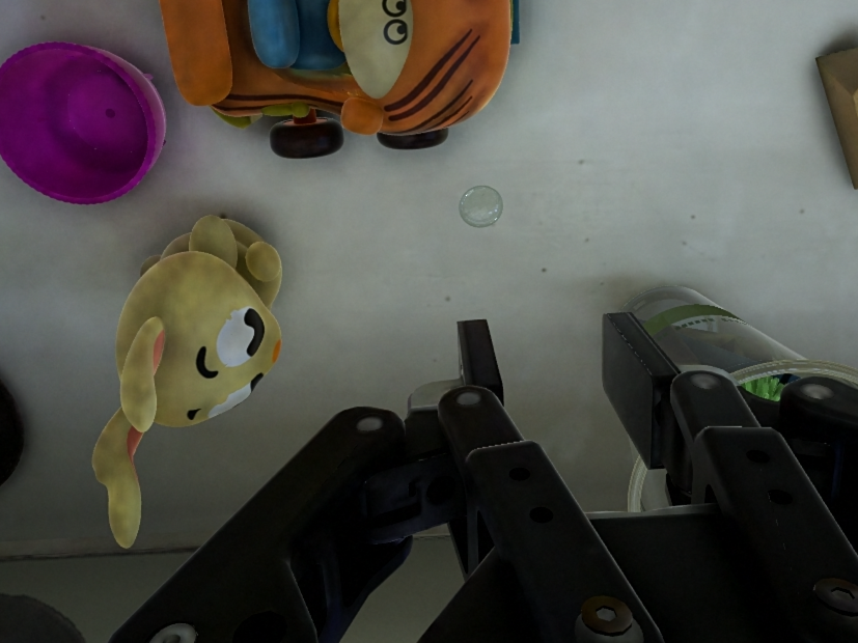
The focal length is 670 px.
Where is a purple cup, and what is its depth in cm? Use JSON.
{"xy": [66, 135], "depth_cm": 27.7}
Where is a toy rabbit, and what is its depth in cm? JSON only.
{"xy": [200, 318], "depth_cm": 21.0}
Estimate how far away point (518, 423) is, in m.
0.338
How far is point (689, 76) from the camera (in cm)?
28.4
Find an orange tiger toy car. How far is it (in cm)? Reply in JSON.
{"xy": [422, 50], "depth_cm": 21.8}
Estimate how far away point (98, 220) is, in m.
0.293
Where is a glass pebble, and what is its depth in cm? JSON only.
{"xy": [480, 205], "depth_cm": 29.1}
